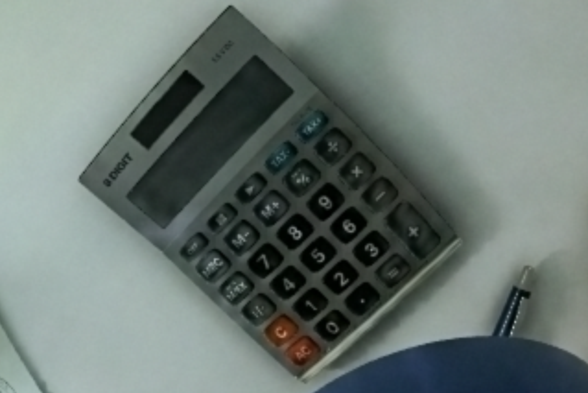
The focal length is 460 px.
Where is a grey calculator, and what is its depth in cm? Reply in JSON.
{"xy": [211, 141], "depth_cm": 18.7}
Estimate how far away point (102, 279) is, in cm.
23.0
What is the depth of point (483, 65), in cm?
18.0
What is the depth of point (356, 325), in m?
0.199
